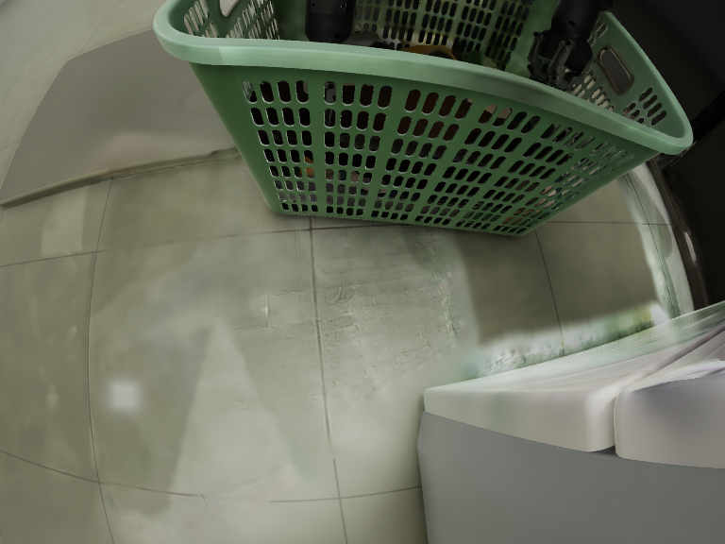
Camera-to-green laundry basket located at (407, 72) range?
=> The z-distance from the camera to the green laundry basket located at (407, 72) is 19.1 centimeters.
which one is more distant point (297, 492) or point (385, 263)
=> Of point (297, 492) and point (385, 263), the one sitting further away is point (385, 263).
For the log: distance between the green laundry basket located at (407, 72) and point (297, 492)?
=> Taking depth into account, the green laundry basket located at (407, 72) and point (297, 492) are 47.5 centimeters apart.
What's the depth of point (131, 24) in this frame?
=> Point (131, 24) is at a depth of 67.4 centimeters.
